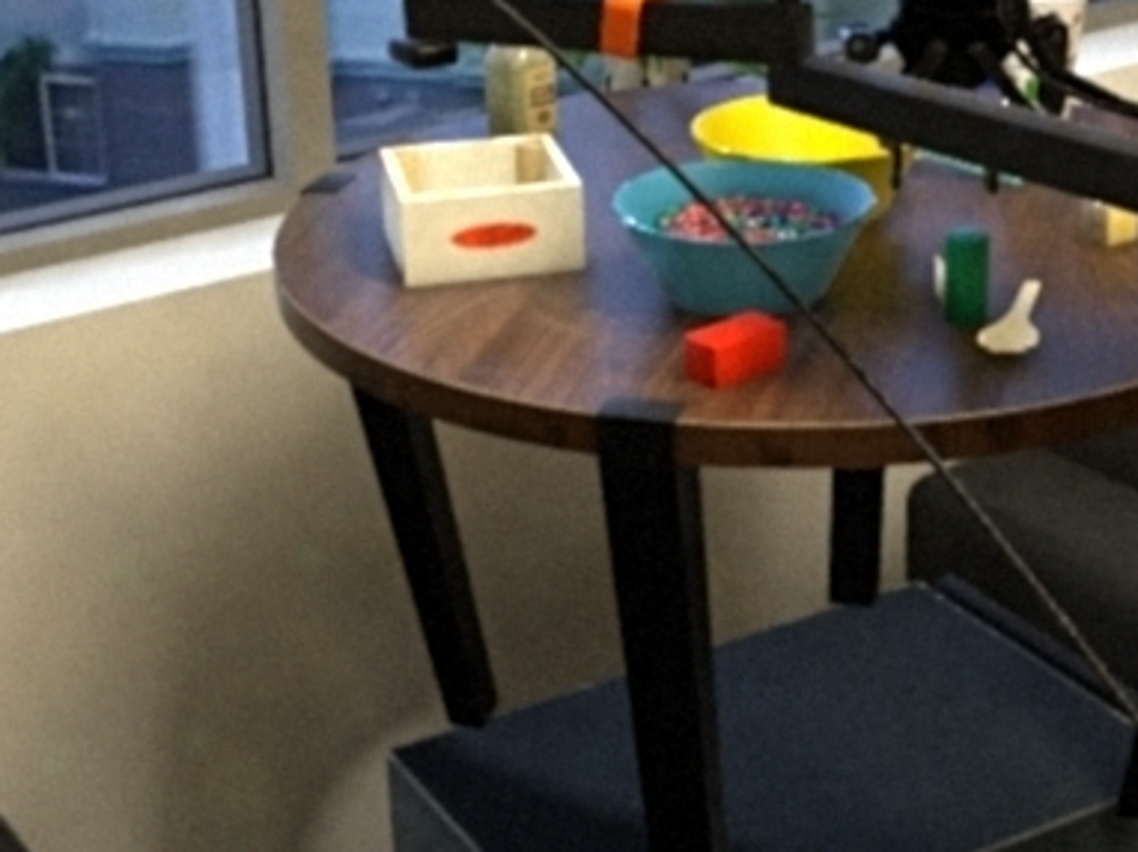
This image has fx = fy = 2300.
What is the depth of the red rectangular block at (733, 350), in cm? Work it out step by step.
Physical size: about 6.7 cm
Edges: (685, 368), (783, 333)
Size in the image = sqrt((783 - 685)^2 + (368 - 333)^2) = 104 px
Distance from the camera = focal length * physical size / size in the image = 2300 * 6.7 / 104 = 148.2 cm
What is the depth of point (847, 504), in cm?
210.9
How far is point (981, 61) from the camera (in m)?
1.452
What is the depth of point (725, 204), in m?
1.595
